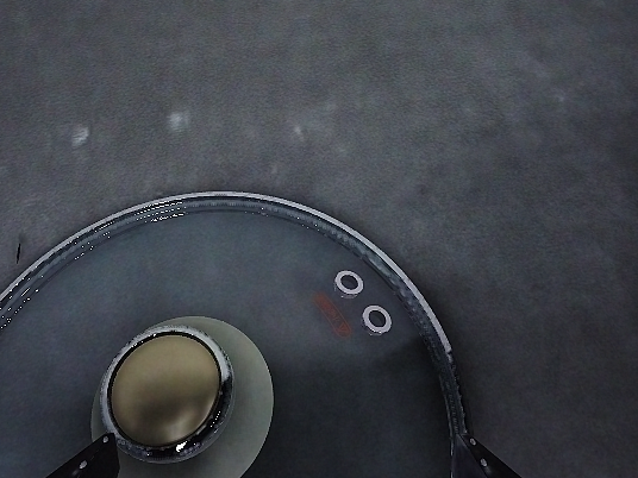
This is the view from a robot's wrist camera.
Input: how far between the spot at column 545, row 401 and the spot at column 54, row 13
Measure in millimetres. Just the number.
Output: 427
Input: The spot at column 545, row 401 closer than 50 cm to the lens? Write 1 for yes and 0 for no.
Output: 1
